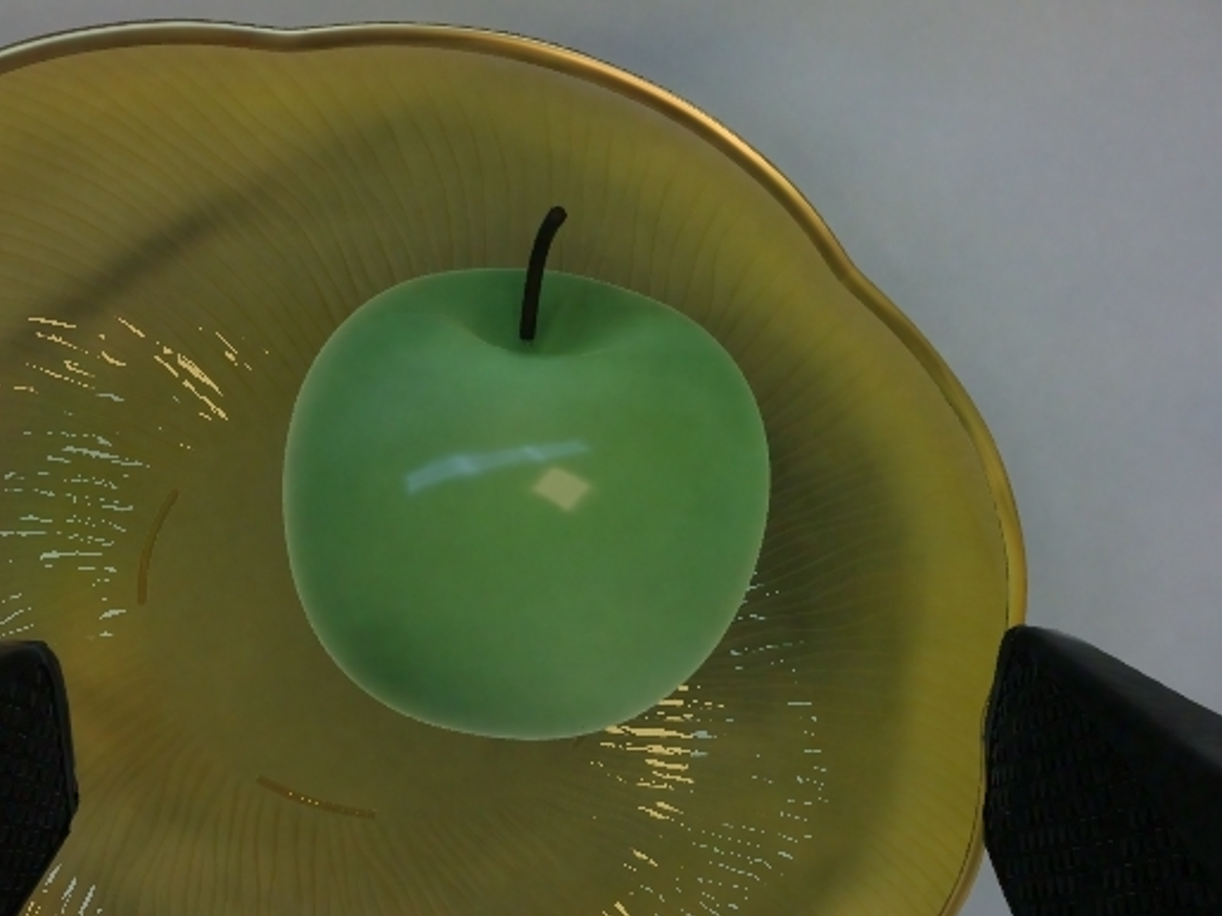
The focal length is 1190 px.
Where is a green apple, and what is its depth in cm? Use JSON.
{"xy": [563, 423], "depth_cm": 15.5}
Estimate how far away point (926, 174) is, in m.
0.22
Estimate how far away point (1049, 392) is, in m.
0.23
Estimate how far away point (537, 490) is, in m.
0.15
